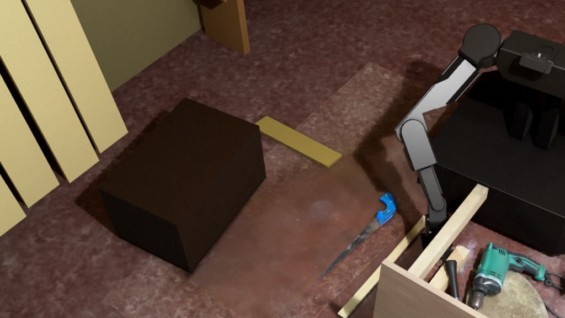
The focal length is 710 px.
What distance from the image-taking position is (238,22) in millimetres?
3327

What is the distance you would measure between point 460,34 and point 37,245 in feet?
7.089

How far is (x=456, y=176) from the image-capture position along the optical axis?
2555 millimetres

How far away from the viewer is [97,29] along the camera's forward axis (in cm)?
310.8

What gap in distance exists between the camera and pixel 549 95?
2413 mm

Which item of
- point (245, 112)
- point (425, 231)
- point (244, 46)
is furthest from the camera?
point (244, 46)

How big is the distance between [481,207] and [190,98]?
4.657ft

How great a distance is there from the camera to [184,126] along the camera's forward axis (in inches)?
107.38

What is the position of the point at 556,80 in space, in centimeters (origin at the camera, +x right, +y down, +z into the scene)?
(85.2, -24.4, 220.2)

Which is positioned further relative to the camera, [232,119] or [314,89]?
[314,89]

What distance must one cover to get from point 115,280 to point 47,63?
2.836ft

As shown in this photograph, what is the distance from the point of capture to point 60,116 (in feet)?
9.302

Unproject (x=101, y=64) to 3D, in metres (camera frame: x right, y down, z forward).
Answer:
(-0.822, -0.427, 3.220)

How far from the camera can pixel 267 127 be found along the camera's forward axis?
3095 mm

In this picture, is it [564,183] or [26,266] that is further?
[26,266]

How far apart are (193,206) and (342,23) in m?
1.521

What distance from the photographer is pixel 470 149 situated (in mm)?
2605
